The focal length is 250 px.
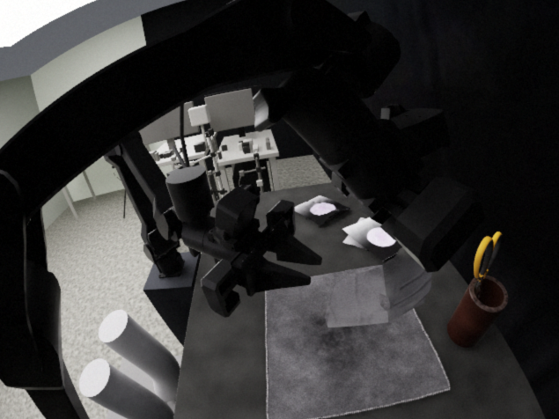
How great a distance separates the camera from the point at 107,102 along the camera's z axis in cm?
8.4

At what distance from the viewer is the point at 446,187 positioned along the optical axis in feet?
0.477

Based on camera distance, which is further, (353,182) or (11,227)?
(353,182)

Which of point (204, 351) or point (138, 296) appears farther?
point (138, 296)

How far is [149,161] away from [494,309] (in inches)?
24.70

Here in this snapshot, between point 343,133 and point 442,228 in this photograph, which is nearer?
point 442,228

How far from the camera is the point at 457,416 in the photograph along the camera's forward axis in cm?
23.0

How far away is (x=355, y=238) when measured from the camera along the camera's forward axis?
0.639 metres

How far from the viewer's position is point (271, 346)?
411mm

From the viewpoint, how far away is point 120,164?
452 millimetres

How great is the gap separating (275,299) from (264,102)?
0.433 meters

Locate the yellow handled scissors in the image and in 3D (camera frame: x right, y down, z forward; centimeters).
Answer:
[490, 246], at (32.1, 5.4, 28.8)

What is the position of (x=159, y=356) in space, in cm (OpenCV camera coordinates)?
(-31.4, 39.4, 54.3)

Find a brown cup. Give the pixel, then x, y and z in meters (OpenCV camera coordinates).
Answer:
[473, 330], at (0.330, 0.199, 0.304)

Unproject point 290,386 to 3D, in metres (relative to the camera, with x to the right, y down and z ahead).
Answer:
(0.022, 0.286, 0.339)

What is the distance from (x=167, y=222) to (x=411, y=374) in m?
0.465

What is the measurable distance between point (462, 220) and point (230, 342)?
43.6 cm

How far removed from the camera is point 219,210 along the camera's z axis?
28.6cm

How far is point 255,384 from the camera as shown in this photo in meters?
0.350
